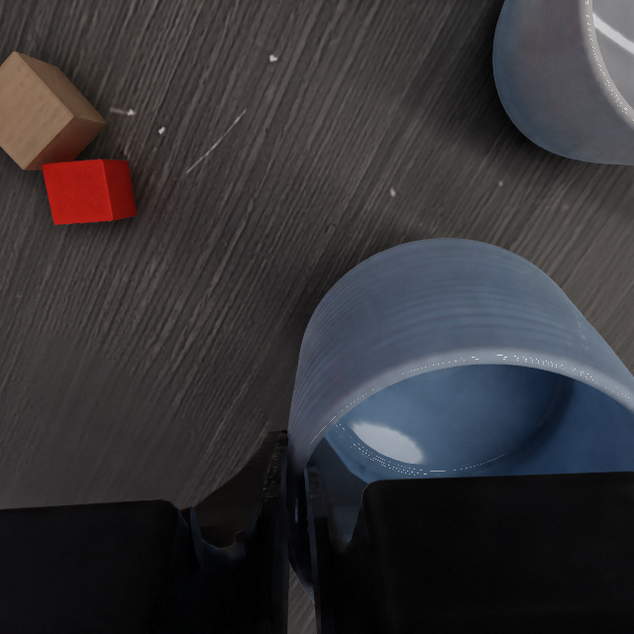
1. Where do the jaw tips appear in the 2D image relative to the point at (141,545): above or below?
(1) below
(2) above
2
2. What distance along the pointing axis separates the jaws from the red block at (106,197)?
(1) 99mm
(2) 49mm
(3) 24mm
1
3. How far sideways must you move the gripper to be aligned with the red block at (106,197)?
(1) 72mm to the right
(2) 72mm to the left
2
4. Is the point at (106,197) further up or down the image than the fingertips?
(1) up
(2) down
1
